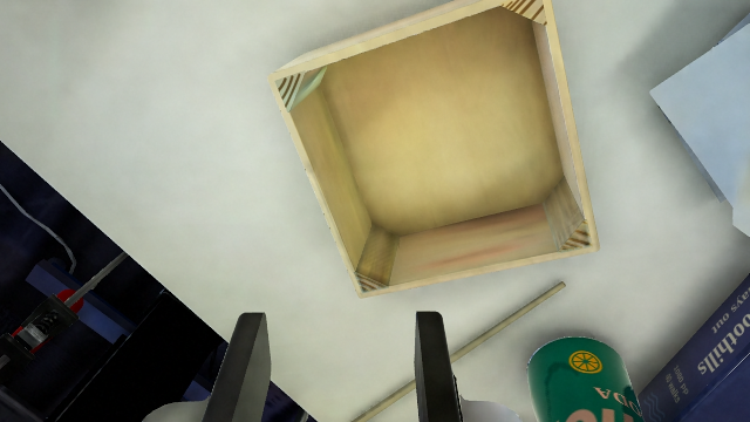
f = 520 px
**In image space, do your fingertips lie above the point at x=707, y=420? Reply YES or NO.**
YES

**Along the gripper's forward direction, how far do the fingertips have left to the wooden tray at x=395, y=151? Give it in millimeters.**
191 millimeters

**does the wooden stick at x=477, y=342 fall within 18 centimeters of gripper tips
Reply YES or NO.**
NO

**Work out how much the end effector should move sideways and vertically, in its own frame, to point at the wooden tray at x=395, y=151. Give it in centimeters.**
2.1 centimeters to the right and 1.7 centimeters down

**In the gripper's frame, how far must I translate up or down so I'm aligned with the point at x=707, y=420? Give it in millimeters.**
164 millimeters down

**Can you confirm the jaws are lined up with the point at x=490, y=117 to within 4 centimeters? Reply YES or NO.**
NO

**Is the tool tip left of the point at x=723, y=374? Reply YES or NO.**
YES

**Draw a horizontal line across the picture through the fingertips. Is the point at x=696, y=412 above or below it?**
below

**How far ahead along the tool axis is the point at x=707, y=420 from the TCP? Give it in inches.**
4.7 inches

